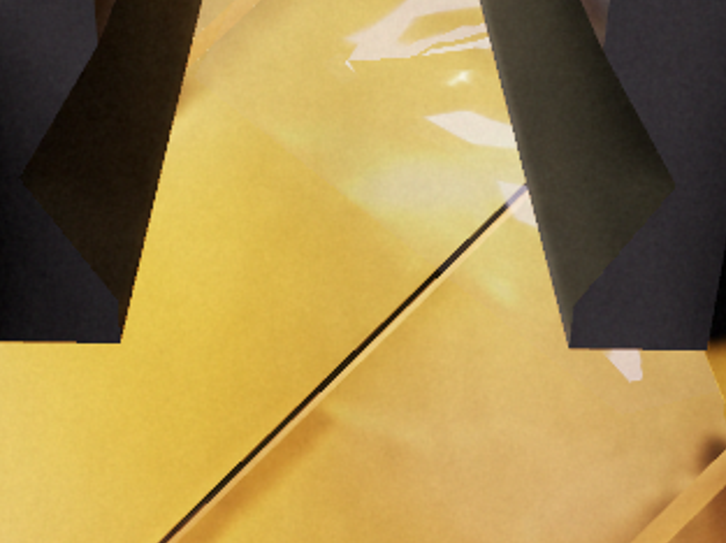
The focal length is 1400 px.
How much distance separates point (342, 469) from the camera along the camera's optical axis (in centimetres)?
18.6

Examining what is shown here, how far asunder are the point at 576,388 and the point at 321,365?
0.112ft

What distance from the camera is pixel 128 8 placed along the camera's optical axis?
0.323 ft

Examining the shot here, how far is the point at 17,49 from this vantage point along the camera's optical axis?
0.220ft

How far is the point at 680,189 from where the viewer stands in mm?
71

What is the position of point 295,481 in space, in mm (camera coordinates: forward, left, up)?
(186, 9, -28)

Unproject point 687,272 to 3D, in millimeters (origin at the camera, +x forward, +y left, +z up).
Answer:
(74, -17, 0)

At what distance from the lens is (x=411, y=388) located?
0.186m

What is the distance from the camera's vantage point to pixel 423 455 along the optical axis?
7.33 inches

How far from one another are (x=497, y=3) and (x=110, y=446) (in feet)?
0.315

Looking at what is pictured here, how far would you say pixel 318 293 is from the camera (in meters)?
0.186

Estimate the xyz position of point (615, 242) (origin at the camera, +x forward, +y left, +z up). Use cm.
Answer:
(7.4, -1.3, 0.2)

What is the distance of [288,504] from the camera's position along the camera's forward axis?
186 mm

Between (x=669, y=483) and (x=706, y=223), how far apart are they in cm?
12.1

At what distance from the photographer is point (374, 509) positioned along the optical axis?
0.186 meters
